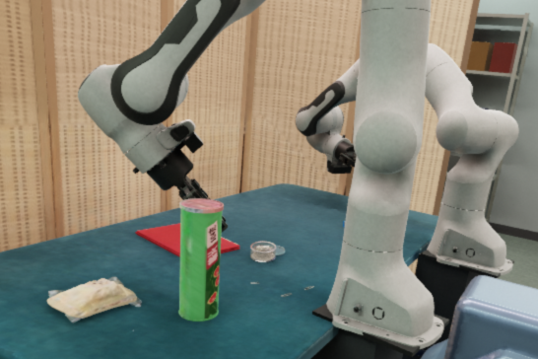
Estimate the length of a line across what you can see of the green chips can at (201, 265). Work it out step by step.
Physical span ≈ 6.4 cm
Endpoints: (180, 265), (219, 266)
Span in pixels = √((219 − 180)² + (266 − 265)²) = 39 px
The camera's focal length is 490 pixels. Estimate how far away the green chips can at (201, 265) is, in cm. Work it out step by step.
Distance from the camera = focal length × physical span / span in pixels = 490 × 6.4 / 39 = 80.4 cm
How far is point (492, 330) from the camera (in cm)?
95.5
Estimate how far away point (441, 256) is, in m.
1.281
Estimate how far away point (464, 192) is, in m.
1.234
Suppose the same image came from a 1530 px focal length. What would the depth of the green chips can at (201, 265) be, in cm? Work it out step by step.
Distance from the camera = focal length × physical span / span in pixels = 1530 × 6.4 / 39 = 251.1 cm
